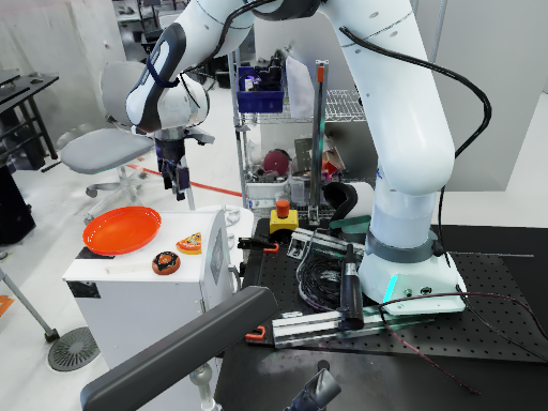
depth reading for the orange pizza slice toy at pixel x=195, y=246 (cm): 84
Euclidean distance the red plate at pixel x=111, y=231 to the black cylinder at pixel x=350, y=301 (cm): 59
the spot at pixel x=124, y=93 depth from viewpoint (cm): 222
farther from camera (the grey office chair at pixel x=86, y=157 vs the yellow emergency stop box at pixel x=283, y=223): grey office chair
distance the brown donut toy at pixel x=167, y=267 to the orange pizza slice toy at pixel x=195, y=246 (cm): 8
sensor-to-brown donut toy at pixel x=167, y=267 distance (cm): 78
